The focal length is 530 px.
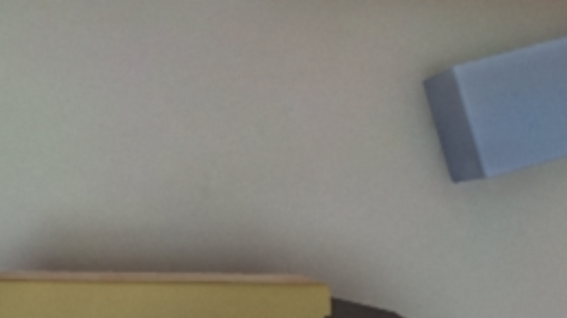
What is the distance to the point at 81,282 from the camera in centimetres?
8.0

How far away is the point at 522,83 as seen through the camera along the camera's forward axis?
0.15m

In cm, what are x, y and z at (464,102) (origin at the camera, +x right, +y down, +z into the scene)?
(3.9, -1.4, 14.3)

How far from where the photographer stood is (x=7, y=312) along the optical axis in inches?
2.99

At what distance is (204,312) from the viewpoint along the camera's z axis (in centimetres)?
8.6

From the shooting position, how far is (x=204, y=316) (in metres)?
0.09

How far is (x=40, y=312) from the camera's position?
0.08 metres

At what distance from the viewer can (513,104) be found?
14.6 cm

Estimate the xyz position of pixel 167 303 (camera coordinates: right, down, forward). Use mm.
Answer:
(-19, 24, 84)

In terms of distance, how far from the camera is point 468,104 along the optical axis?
0.469ft
